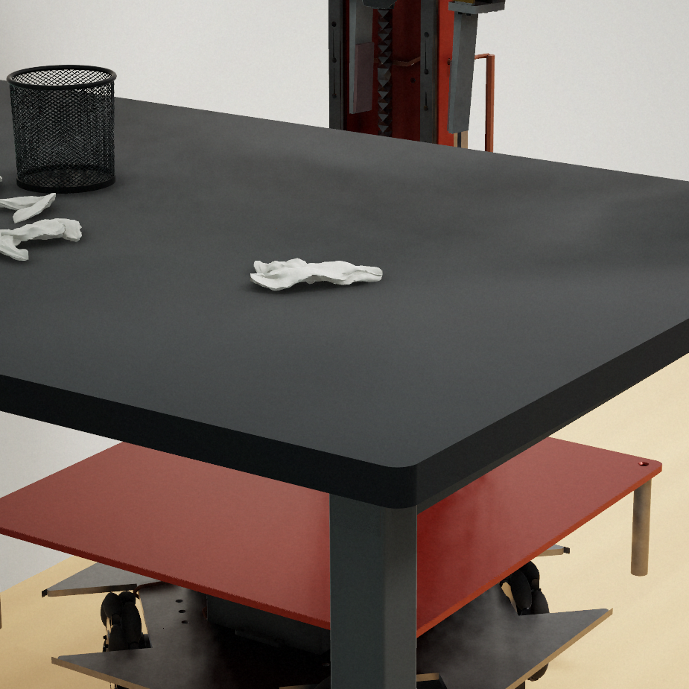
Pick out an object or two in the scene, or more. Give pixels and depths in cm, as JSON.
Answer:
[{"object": "white crumpled tissue", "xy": [336, 270], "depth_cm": 159.1}, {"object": "black mesh waste bin", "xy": [73, 176], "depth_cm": 184.8}]

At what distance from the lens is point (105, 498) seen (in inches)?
96.72

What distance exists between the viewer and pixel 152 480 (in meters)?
2.507

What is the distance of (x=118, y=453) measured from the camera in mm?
2589

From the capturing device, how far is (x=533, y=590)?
252.8 cm

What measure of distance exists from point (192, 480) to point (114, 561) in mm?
230

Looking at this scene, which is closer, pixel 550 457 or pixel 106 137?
pixel 106 137

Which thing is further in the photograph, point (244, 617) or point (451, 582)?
point (244, 617)

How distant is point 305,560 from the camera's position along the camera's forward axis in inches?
90.31

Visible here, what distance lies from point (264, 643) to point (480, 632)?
9.29 inches

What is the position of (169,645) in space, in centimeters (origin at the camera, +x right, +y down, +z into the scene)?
(-19.0, 32.6, 241.4)

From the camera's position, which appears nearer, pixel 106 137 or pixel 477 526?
pixel 106 137

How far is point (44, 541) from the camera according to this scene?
2.349m

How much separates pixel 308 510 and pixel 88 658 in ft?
0.930

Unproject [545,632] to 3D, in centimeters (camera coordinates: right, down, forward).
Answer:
(22.0, 31.5, 244.0)

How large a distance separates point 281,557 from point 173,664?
0.594ft

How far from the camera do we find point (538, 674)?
8.338ft

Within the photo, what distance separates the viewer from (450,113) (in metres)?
1.682
